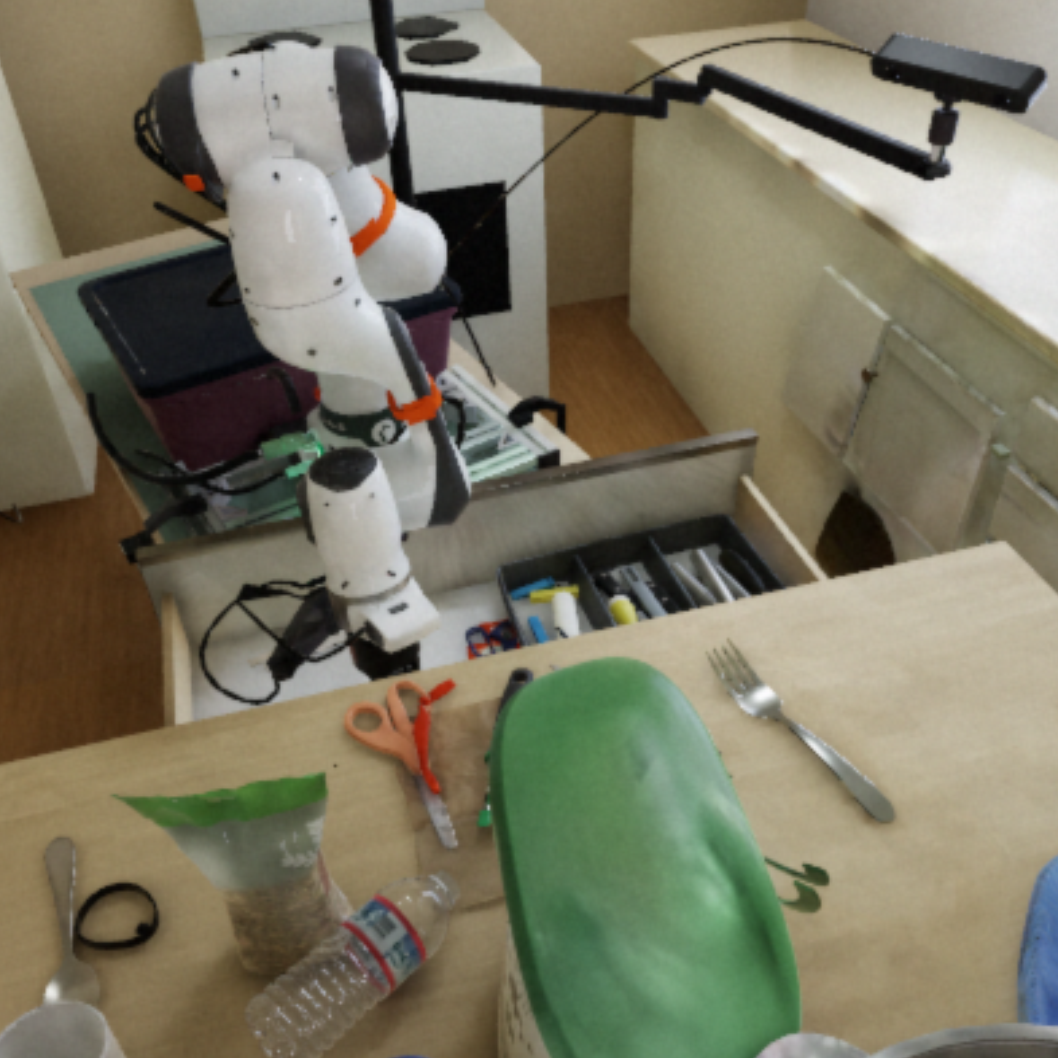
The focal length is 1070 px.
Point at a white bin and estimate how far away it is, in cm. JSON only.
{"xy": [593, 878], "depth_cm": 60.7}
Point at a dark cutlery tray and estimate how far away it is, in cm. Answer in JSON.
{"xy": [655, 566], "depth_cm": 141.4}
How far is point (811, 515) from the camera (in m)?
2.437
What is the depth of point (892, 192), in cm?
197.8
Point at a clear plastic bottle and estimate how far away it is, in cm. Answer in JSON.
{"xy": [324, 978], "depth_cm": 74.8}
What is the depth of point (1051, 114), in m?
2.161
